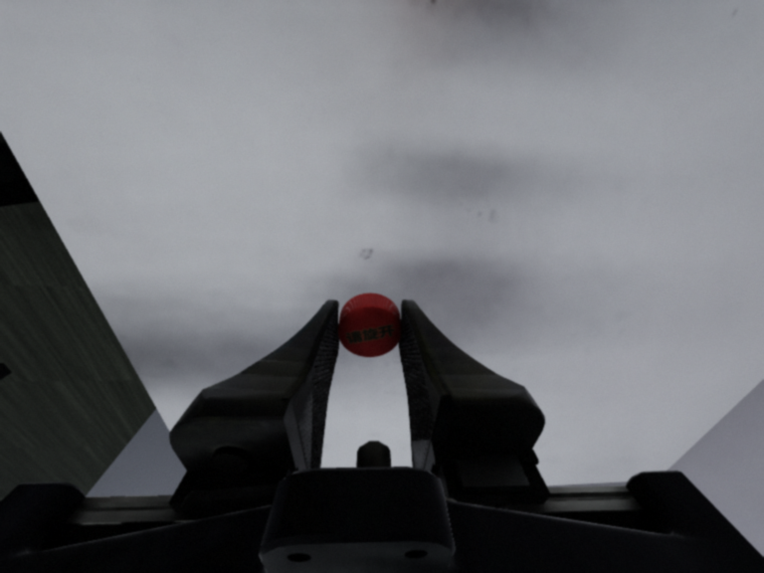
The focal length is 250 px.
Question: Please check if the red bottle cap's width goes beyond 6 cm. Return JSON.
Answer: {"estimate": false}

